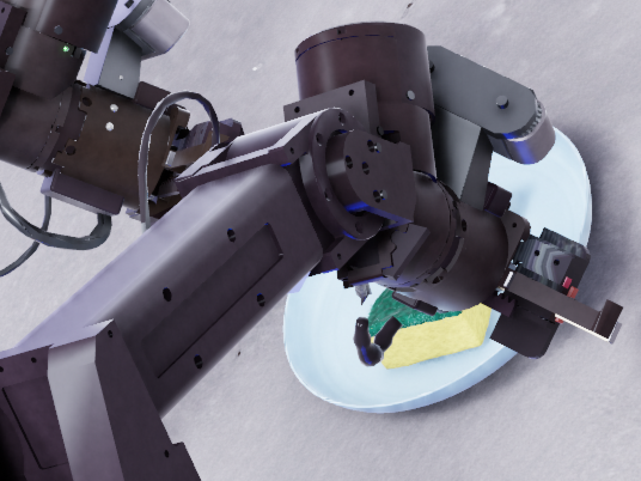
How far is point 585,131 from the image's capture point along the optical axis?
164.6cm

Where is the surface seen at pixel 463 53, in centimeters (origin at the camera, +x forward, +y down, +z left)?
(175.9, -11.1, -8.5)

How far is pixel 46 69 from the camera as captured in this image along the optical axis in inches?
62.94

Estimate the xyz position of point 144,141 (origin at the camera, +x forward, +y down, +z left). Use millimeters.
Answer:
(1290, -43, 77)

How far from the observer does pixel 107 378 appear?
1.090 meters

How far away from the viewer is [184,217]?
1.239 m

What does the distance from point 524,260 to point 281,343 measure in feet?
0.928

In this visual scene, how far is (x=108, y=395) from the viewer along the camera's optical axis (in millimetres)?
1088

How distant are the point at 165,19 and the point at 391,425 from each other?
0.842ft

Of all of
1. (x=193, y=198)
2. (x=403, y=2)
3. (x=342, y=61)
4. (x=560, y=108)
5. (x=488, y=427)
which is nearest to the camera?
(x=193, y=198)

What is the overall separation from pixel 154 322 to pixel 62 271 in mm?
718

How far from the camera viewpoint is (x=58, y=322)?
1.156 metres

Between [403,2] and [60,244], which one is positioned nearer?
[60,244]

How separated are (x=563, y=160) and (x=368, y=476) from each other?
20.6cm

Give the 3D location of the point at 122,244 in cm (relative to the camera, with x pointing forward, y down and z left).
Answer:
(184.4, 0.3, 12.3)

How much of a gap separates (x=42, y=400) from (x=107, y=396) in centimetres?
4.3

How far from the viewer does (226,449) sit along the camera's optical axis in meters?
1.658

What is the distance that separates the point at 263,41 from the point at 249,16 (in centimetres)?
3.5

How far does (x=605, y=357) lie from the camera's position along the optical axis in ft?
4.994

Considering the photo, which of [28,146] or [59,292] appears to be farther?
[59,292]

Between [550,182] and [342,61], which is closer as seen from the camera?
[342,61]

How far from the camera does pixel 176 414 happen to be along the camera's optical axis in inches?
67.10

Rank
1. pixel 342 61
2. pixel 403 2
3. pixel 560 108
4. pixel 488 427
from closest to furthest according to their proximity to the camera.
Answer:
pixel 342 61 → pixel 488 427 → pixel 560 108 → pixel 403 2
